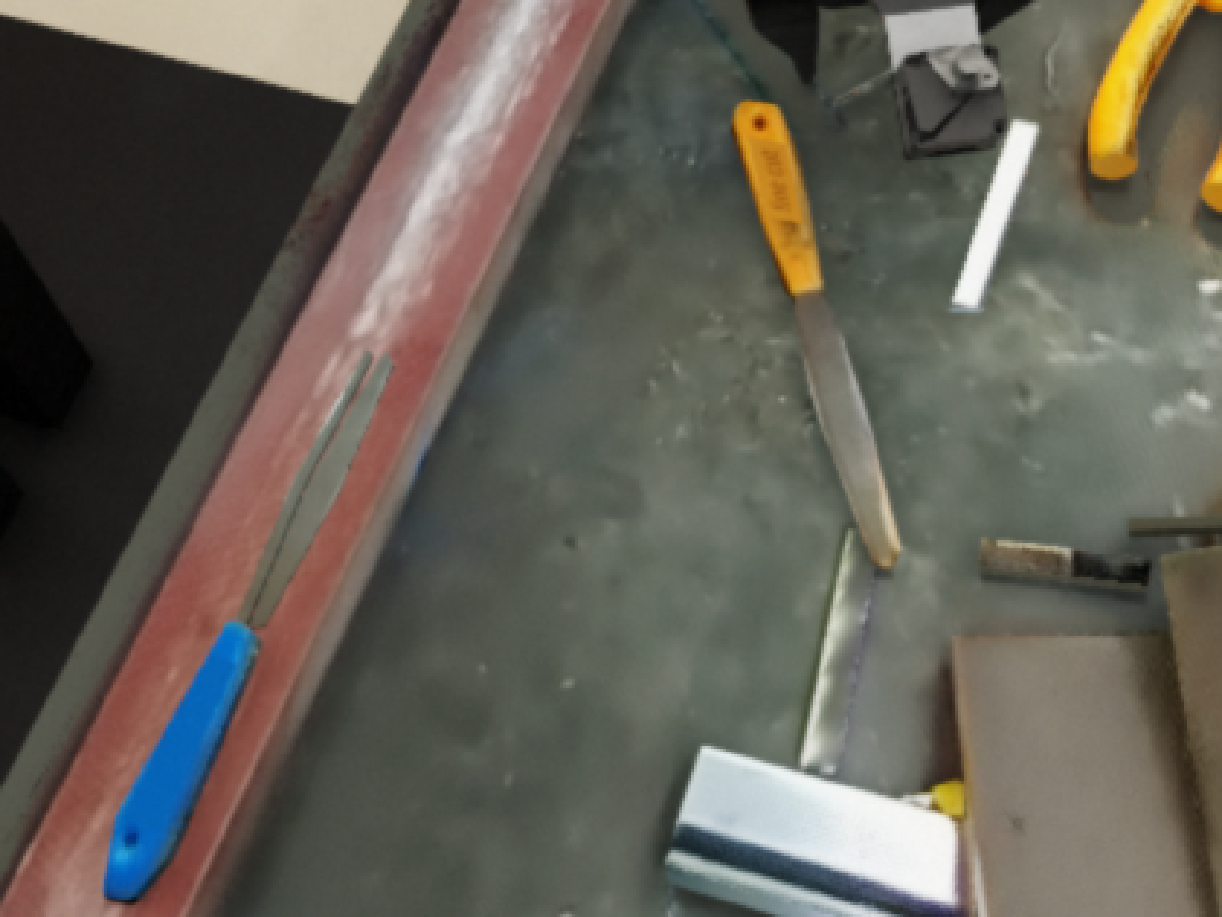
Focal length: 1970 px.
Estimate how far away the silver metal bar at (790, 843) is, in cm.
57.7
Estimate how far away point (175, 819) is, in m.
0.564
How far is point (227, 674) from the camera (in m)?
0.584
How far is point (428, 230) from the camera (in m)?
0.664
